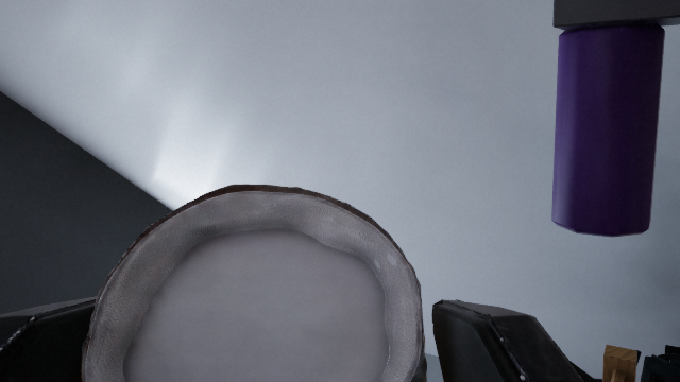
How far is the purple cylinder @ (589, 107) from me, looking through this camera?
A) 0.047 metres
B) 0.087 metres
B
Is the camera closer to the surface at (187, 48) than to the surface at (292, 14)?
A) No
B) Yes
A
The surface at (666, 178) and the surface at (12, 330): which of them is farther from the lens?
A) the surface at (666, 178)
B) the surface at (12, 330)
A
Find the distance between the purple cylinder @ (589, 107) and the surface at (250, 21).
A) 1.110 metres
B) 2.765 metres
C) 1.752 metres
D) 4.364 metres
A
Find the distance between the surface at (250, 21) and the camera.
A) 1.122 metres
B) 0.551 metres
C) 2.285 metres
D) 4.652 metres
A
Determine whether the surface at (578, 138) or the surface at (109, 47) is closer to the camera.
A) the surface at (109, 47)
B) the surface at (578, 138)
B
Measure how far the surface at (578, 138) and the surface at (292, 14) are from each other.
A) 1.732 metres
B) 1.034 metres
B
